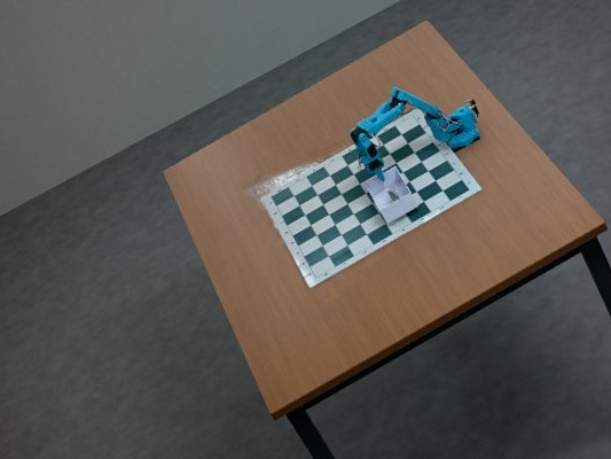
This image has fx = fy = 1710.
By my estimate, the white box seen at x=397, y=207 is 4.41 meters from the camera.
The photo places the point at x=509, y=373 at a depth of 4.95 meters.
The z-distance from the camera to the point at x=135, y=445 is 5.45 meters.
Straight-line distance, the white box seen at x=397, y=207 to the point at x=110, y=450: 1.58 meters.
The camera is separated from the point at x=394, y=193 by 4.43 meters.
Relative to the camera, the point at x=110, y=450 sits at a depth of 5.49 meters.
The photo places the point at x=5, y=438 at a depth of 5.80 meters.
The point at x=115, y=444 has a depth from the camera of 5.51 meters.
